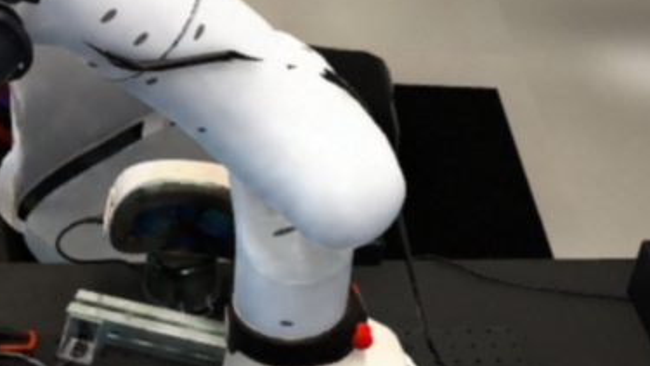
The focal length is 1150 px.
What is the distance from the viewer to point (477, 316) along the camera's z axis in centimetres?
143.0

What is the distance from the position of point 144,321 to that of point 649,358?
606 mm

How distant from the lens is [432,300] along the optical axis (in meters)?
1.447

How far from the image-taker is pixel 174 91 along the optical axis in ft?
2.870

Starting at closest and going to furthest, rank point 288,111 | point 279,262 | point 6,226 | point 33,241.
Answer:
point 288,111
point 279,262
point 33,241
point 6,226

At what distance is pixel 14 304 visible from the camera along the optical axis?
4.526ft

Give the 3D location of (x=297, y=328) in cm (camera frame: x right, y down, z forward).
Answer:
(-2.5, 13.5, 107.9)

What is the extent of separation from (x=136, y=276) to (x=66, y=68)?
537mm

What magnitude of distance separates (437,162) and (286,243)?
190.9 cm

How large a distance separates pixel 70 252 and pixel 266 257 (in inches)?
34.29

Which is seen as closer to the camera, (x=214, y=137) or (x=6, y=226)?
(x=214, y=137)

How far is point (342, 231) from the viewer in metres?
0.924

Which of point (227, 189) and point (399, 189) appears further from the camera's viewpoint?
point (227, 189)

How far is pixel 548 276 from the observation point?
4.940 feet

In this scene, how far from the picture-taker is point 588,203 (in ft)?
9.301

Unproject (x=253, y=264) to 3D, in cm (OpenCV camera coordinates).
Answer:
(-6.4, 7.4, 105.2)

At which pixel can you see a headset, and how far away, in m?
(174, 188), 1.302 m

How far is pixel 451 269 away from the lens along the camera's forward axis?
1.500 m
